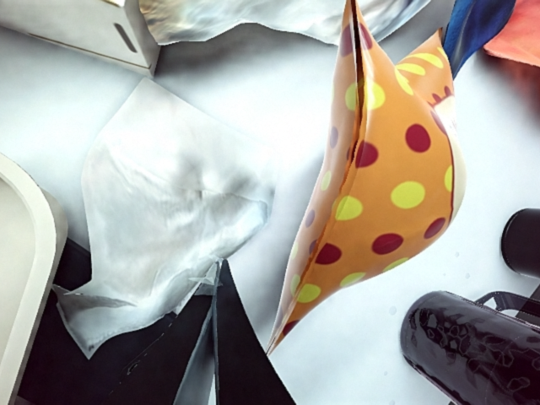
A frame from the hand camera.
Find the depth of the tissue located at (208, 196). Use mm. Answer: 143 millimeters.
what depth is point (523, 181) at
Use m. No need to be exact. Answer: 0.24 meters.
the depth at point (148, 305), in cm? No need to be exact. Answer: 13 centimeters.
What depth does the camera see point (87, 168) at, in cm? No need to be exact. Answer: 12 centimeters.
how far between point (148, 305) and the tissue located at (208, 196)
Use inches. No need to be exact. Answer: 3 inches.
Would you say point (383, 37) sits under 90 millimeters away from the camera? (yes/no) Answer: No.
